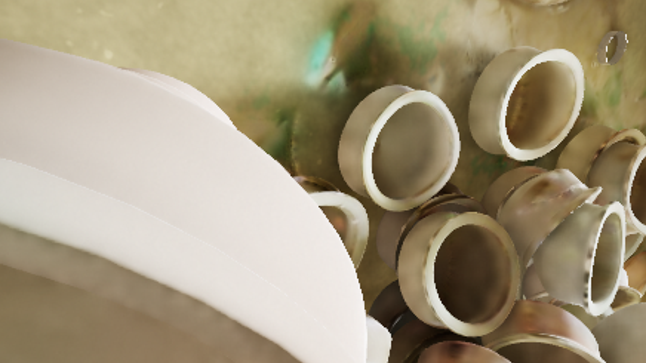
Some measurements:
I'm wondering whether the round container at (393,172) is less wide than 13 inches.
yep
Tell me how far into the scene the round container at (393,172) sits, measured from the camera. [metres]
~0.449 metres
